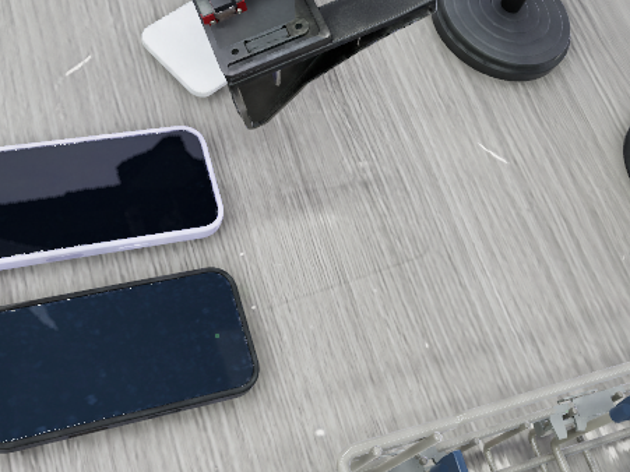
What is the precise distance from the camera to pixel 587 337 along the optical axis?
1.830 ft

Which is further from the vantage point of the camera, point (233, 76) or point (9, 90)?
point (9, 90)

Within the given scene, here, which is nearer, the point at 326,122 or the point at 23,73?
the point at 23,73

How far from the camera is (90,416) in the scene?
0.441 metres

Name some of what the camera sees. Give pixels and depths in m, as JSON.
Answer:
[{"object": "black phone", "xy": [203, 338], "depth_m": 0.475}, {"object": "lavender phone", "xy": [17, 196], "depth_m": 0.483}]

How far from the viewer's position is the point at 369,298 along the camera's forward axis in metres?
0.529

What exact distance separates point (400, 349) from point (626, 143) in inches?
10.01

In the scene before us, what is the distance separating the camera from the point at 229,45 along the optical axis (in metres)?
0.361

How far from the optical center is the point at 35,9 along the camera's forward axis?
0.557 m

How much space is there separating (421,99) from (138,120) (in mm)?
205

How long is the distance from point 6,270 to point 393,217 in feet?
0.802

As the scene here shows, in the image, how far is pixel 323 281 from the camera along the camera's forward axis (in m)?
0.525

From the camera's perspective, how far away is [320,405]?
49.1 cm

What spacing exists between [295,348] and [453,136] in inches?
7.98

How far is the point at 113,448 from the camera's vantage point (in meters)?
0.450

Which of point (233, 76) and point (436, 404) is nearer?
point (233, 76)

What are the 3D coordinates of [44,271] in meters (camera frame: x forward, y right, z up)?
(0.481, -0.156, -0.021)

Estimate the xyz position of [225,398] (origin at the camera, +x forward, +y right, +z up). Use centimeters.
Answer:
(46.8, -4.9, -8.9)
